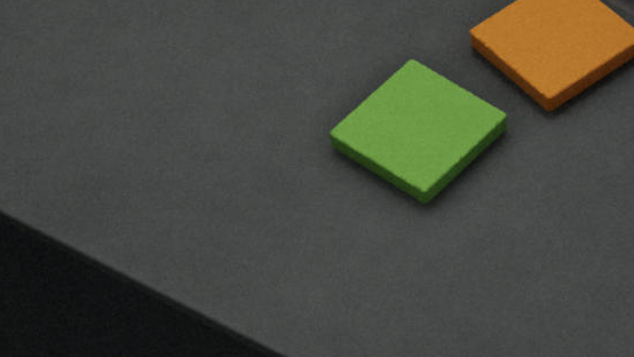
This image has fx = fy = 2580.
Estimate the camera's range to the orange square tile at pixel (538,33).
Approximately 541 millimetres
Give me the depth of the surface at (579,141).
Approximately 527 millimetres
Please report the distance between the lens and the green square tile at pixel (396,120).
Approximately 529 millimetres
